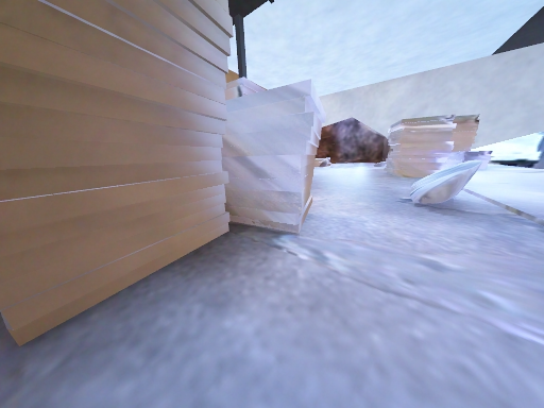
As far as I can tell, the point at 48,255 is 6 centimeters from the camera.
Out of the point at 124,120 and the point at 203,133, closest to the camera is the point at 124,120.
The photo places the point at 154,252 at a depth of 9 centimeters.
